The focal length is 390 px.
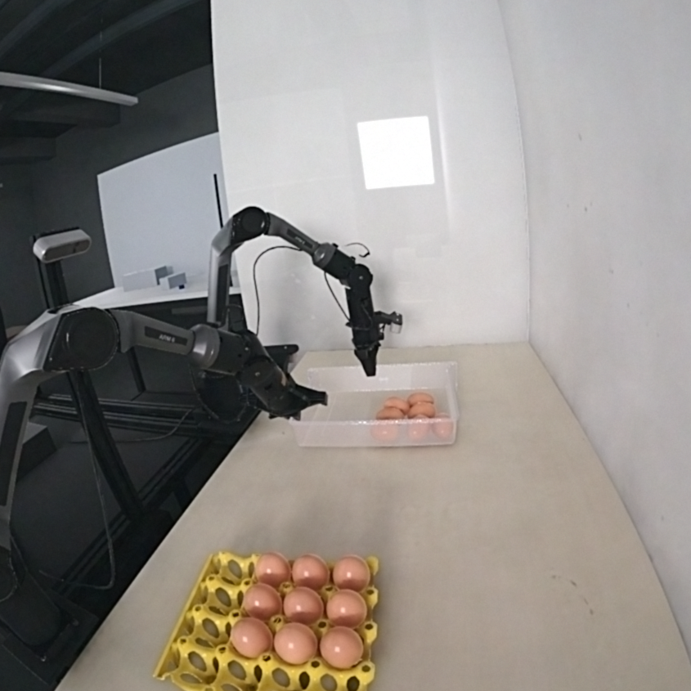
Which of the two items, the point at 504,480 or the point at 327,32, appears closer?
the point at 504,480

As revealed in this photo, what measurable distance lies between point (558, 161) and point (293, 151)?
72.3 centimetres

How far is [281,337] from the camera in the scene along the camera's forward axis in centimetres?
123.6

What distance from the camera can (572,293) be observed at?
68.0 cm

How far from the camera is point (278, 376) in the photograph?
591 mm

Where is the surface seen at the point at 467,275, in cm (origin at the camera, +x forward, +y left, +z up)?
(105.1, -34.8, 19.7)

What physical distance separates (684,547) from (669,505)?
61 mm

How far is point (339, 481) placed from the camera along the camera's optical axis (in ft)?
2.04

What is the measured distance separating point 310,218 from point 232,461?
714mm

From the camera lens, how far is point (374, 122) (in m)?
0.95

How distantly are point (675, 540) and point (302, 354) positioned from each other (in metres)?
1.10

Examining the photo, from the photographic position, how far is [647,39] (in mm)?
241

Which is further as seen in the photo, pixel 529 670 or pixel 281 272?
pixel 281 272

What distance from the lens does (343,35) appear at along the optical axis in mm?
860

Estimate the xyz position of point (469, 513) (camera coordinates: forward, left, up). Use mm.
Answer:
(508, -180, -246)

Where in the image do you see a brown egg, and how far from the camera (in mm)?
(265,600), 338 mm

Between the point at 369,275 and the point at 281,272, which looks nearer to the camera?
the point at 369,275

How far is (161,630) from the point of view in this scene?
0.35 m
